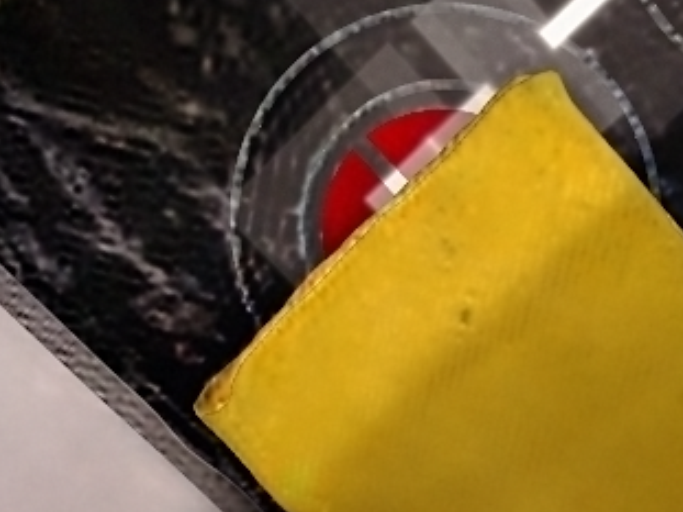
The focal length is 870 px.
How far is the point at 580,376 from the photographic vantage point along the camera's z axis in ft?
0.589

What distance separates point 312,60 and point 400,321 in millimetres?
56

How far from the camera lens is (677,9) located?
0.173m

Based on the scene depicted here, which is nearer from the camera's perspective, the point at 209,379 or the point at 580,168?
the point at 580,168

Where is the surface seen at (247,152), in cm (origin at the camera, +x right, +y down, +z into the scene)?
(-1.9, -2.1, 18.6)

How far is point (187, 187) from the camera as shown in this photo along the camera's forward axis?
7.40 inches

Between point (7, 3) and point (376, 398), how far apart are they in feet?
0.359

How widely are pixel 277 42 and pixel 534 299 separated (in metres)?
0.074

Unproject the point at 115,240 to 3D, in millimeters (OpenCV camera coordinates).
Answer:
(-48, -3, 191)

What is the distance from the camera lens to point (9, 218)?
0.631 feet

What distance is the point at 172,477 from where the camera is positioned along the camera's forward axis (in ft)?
0.666

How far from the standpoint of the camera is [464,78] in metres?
0.179

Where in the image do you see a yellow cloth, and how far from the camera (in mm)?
[499,319], 179 mm

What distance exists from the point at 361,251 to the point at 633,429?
0.228 feet

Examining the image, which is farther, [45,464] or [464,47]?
[45,464]

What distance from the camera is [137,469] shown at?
0.203m

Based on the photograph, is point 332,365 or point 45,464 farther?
point 45,464

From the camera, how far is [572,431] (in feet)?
0.596
